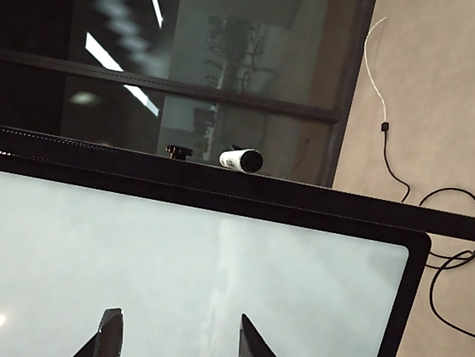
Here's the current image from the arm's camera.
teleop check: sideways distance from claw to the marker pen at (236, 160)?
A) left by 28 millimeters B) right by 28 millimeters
B
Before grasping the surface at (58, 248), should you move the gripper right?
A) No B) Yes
A
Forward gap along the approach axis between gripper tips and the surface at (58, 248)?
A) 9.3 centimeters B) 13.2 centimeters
B
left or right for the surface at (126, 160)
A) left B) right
A
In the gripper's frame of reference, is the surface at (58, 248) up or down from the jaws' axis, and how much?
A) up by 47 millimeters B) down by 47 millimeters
B
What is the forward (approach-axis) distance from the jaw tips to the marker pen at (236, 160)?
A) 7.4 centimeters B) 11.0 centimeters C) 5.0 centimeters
B
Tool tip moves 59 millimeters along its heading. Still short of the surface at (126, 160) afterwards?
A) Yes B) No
A
